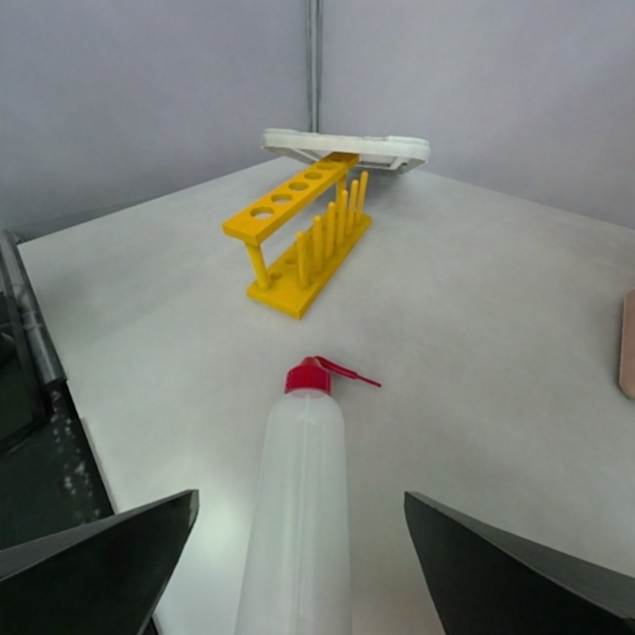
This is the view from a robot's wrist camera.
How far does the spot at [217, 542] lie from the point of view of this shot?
12.8 centimetres
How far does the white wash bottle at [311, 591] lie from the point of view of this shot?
8.4 centimetres
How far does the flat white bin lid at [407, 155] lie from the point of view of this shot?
22.7 centimetres
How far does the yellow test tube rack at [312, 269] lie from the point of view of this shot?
25.8 centimetres
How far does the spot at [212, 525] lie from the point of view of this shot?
13.3 centimetres
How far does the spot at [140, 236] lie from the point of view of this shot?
32.5 centimetres
